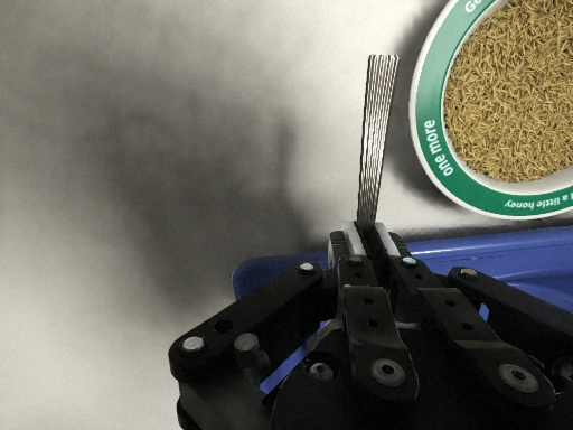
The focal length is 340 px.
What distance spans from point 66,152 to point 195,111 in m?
0.114

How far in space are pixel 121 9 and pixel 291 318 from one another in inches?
9.85

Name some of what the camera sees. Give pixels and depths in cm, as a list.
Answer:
- rice [485, 59]: 21.0 cm
- white bowl [458, 25]: 19.3 cm
- ribbed spoon [376, 133]: 14.6 cm

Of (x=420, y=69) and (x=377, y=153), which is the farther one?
(x=420, y=69)

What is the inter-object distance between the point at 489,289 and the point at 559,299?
23.7 centimetres

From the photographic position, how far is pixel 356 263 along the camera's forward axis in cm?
12.1

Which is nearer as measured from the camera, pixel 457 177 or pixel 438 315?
pixel 438 315

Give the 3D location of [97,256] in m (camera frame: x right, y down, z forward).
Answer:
(-0.172, 0.038, 0.308)

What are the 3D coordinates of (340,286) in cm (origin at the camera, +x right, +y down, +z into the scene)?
(1.8, 2.3, 11.0)

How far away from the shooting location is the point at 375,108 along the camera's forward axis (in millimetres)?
143

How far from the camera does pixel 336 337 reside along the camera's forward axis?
3.39 inches

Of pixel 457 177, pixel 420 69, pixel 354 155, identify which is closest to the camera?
pixel 420 69

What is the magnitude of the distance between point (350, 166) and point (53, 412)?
0.425 metres

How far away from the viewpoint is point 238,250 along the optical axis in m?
0.302

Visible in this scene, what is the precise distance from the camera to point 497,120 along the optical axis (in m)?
0.223

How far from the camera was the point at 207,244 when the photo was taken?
0.301 meters

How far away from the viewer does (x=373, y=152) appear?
0.148 meters

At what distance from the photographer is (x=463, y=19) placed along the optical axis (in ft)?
0.630
